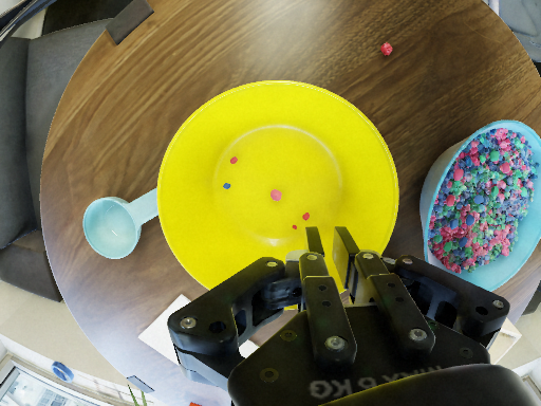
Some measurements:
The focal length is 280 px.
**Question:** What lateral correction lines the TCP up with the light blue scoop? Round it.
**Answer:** Probably 21 centimeters to the left.

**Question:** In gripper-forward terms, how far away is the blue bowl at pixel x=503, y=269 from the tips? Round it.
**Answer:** Still 4 centimeters.

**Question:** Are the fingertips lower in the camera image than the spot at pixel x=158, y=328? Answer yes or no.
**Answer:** No.

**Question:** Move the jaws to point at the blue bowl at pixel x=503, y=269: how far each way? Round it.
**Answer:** Move 22 centimeters to the right and 6 centimeters down.

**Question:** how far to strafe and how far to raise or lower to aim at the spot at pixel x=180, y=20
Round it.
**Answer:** Slide 12 centimeters to the left and 17 centimeters up.

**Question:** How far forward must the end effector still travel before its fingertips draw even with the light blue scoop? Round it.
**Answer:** 8 centimeters forward.

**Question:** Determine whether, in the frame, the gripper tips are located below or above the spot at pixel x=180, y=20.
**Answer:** The gripper tips appear below the spot at pixel x=180, y=20 in the frame.

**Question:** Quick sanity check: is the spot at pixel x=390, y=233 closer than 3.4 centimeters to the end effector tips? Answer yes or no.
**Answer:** no

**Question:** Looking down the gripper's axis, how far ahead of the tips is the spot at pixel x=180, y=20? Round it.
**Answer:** Something like 9 centimeters.

